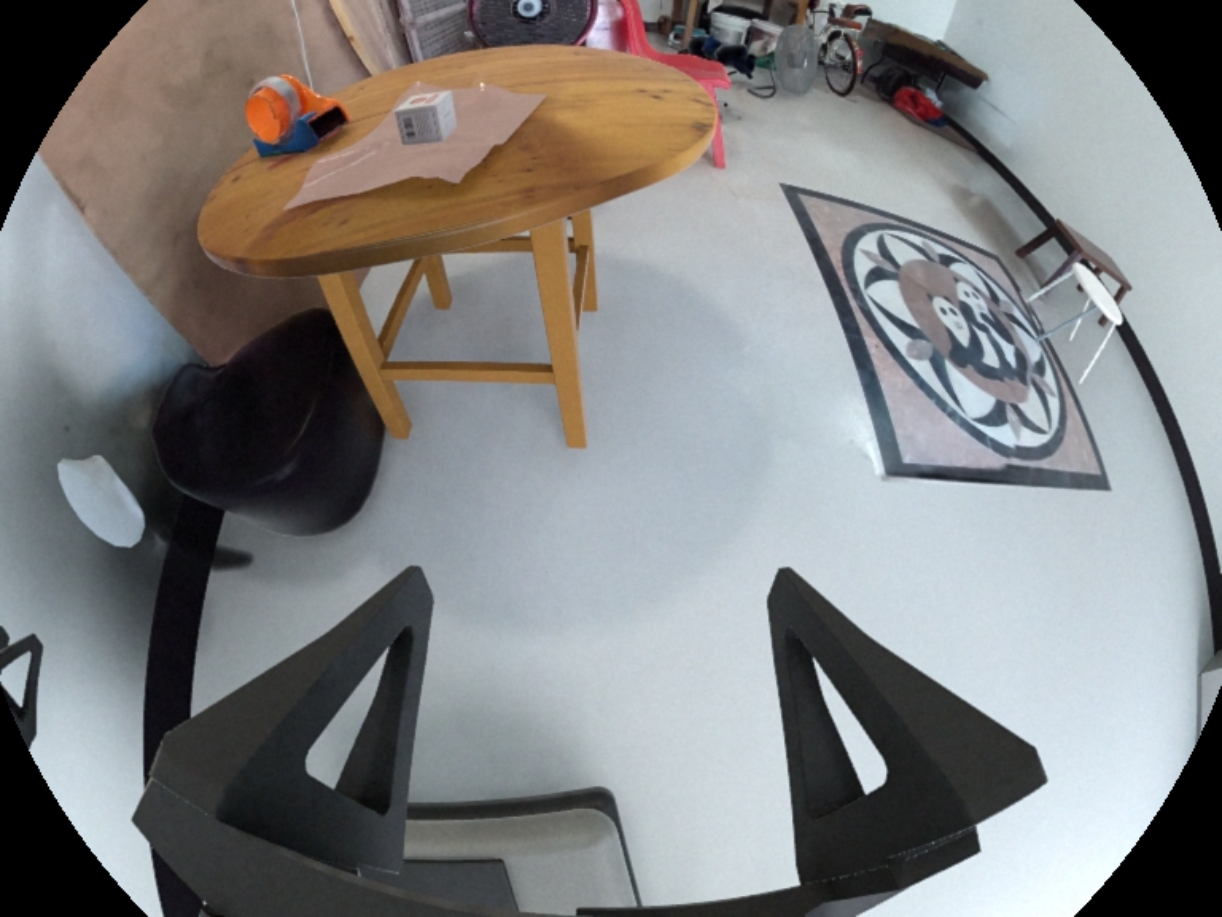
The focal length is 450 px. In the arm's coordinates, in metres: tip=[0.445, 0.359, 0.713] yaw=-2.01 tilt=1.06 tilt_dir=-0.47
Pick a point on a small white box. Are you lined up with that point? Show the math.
Small white box: at (427, 113)
Going straight down, the gripper lands at: (591, 652)
Error right in the image ~ -0.163 m
Error up in the image ~ 0.397 m
Image right, in the arm's axes = (cos(yaw), sin(yaw)) = (cos(-2.01), sin(-2.01)) = (-0.425, -0.905)
Image up, in the arm's axes = (-sin(yaw), cos(yaw)) = (0.905, -0.425)
Move = error right * image right + error up * image up = -0.163 * (-0.425, -0.905) + 0.397 * (0.905, -0.425) = (0.429, -0.021) m
New position = tip + move = (0.445, 0.359) + (0.429, -0.021) = (0.874, 0.338) m
Distance to move = sqrt(0.429**2 + (-0.021)**2) = 0.430 m
Lined up (within 0.02 m)? 0.430 >= 0.02, so no
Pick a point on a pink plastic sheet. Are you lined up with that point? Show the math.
Pink plastic sheet: at (467, 148)
Going straight down, the gripper lands at: (591, 652)
Error right in the image ~ -0.116 m
Error up in the image ~ 0.350 m
Image right, in the arm's axes = (cos(yaw), sin(yaw)) = (cos(-2.01), sin(-2.01)) = (-0.425, -0.905)
Image up, in the arm's axes = (-sin(yaw), cos(yaw)) = (0.905, -0.425)
Move = error right * image right + error up * image up = -0.116 * (-0.425, -0.905) + 0.350 * (0.905, -0.425) = (0.366, -0.044) m
New position = tip + move = (0.445, 0.359) + (0.366, -0.044) = (0.811, 0.315) m
Distance to move = sqrt(0.366**2 + (-0.044)**2) = 0.369 m
Lined up (within 0.02 m)? 0.369 >= 0.02, so no
